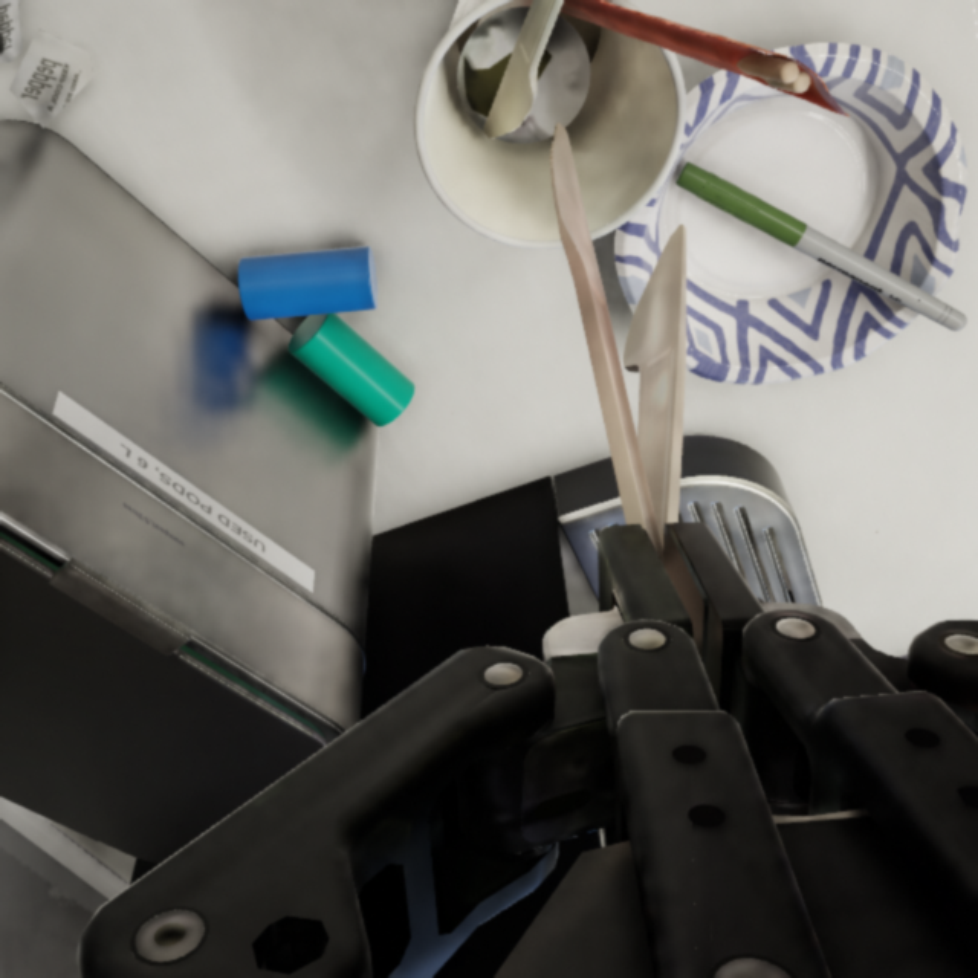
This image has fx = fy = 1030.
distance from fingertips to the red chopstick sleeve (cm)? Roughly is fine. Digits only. 12
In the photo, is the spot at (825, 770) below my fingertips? yes
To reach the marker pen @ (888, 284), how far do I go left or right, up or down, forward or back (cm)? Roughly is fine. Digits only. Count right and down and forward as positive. [17, 0, 30]
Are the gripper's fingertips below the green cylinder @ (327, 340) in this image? yes
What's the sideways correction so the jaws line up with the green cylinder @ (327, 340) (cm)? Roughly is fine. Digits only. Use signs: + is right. -9
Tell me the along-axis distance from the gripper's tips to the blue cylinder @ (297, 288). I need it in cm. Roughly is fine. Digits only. 32
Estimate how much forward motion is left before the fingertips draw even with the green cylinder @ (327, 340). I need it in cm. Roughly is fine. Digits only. 33
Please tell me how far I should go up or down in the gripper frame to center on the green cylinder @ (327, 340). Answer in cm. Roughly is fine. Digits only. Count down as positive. 3
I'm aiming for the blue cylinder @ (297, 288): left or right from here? left
